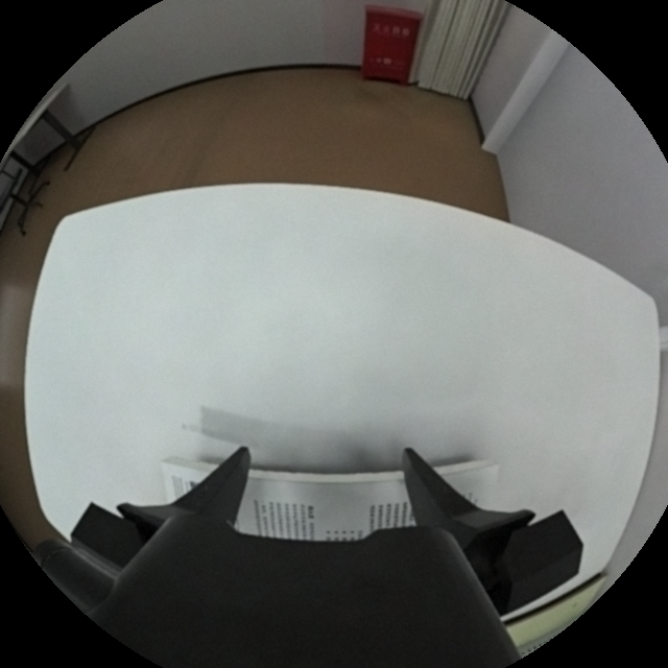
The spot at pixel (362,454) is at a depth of 201 mm.
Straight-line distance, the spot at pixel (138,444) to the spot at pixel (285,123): 1551 mm.
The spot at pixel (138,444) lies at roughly 201 mm from the camera.
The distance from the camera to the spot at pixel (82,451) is 197 mm.
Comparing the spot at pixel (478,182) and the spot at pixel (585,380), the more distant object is the spot at pixel (478,182).
